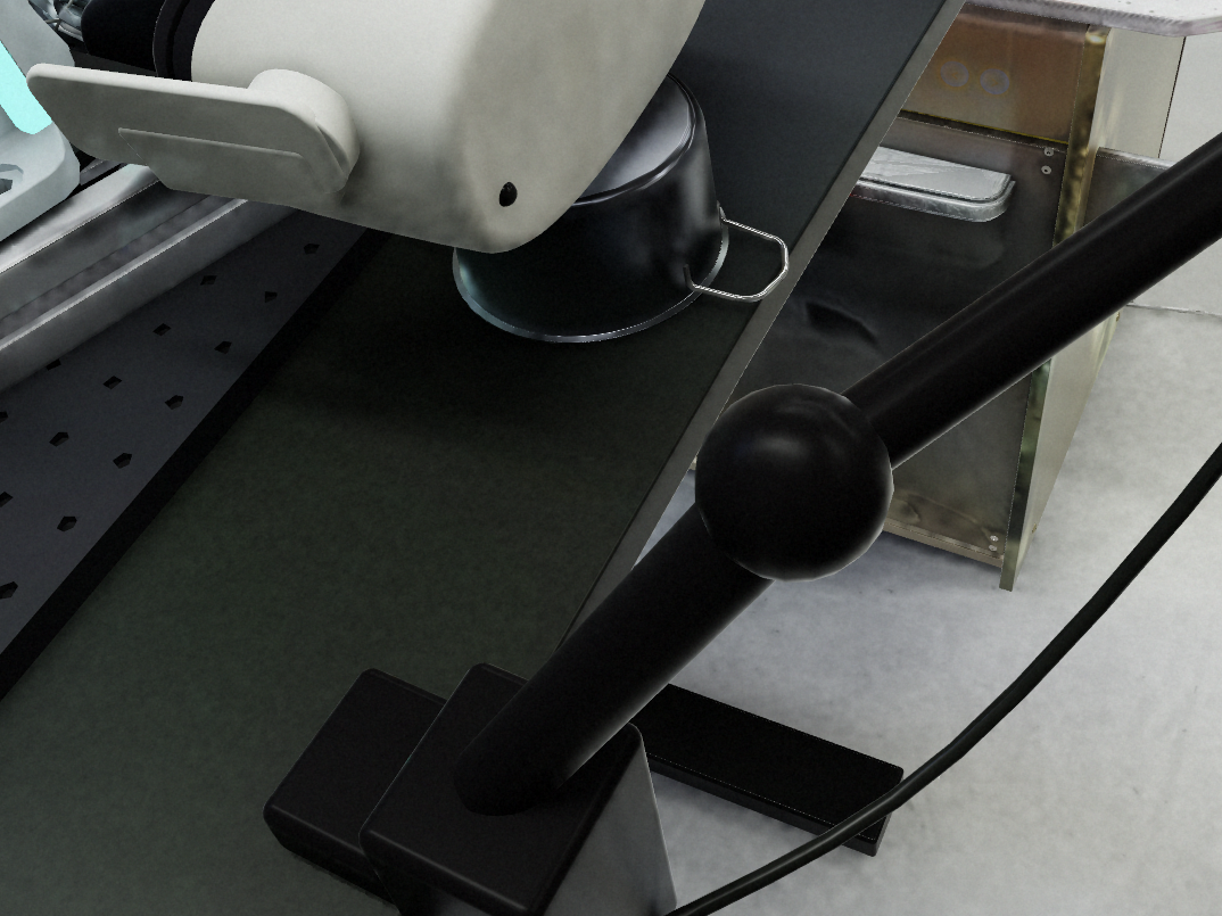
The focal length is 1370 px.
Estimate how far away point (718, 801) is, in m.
1.093
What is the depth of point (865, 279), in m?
1.018
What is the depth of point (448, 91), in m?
0.317
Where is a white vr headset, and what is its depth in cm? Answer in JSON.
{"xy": [440, 48], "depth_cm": 31.4}
